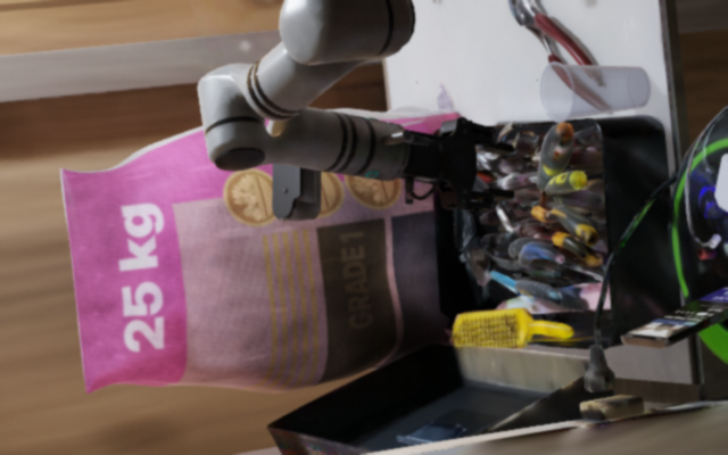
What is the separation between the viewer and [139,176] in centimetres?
267.8

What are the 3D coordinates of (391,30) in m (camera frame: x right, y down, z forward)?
(0.024, -0.167, 2.115)

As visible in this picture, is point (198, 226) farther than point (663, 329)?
Yes

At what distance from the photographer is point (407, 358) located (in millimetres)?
2828

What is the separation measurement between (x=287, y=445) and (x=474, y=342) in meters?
0.238

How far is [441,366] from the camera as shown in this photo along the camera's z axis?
2.838 metres

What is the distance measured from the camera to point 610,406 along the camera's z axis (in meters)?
2.478

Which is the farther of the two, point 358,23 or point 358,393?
point 358,393

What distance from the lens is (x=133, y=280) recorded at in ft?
8.704

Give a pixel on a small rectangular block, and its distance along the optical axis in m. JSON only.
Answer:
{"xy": [621, 404], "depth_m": 2.484}

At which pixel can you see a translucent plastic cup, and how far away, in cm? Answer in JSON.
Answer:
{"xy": [564, 104], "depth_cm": 259.0}

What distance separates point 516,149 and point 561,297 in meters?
0.226

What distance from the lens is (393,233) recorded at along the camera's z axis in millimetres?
2806

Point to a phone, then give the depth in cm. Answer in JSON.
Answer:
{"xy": [700, 308], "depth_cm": 240.1}

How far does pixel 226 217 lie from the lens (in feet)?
8.815

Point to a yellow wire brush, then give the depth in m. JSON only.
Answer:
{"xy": [514, 328], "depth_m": 2.702}

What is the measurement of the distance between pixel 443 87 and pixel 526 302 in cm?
37.0

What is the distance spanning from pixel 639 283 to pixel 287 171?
396mm

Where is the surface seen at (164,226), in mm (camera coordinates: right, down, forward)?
(-212, -1, 2655)

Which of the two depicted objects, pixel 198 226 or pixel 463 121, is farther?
pixel 198 226

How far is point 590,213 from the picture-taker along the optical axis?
2599mm
